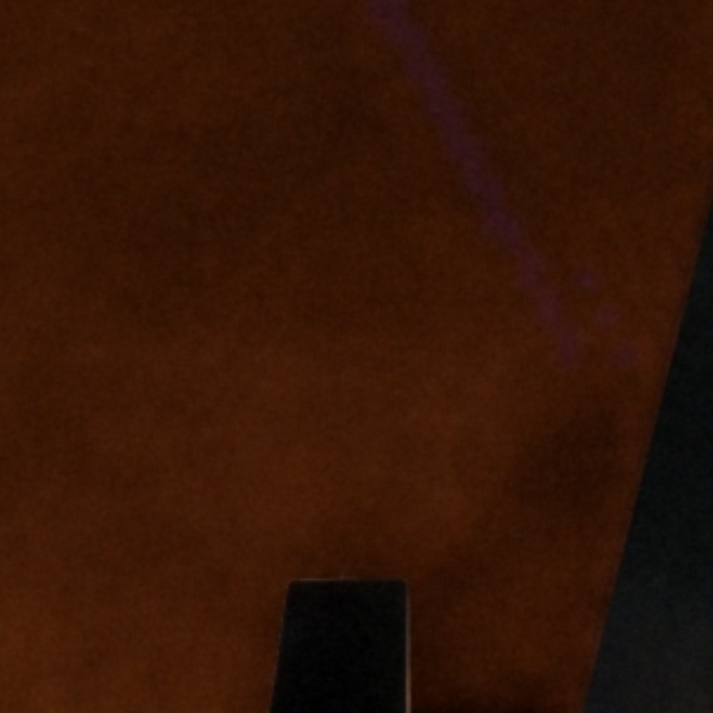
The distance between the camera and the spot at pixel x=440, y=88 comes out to 15.7 cm.
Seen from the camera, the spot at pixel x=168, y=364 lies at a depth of 14.3 cm.
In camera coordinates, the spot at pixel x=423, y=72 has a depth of 15.8 cm.
